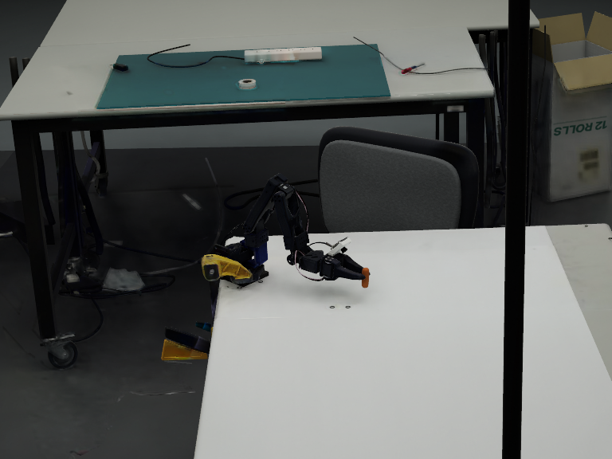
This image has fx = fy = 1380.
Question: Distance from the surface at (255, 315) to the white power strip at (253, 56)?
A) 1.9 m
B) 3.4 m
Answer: A

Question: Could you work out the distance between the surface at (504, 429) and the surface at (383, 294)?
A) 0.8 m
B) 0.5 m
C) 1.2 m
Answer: C

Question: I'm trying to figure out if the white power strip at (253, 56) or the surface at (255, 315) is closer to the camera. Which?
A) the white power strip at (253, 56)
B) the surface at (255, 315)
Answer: B

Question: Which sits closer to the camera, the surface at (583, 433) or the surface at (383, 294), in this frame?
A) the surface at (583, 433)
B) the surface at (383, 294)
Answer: A

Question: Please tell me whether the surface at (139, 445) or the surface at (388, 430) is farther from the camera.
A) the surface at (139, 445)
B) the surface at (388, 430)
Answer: A

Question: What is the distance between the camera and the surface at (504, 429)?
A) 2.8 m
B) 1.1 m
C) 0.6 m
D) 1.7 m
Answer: D

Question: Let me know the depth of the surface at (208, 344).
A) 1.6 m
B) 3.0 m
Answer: B

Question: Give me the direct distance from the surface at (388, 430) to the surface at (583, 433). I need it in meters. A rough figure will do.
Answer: 0.3 m

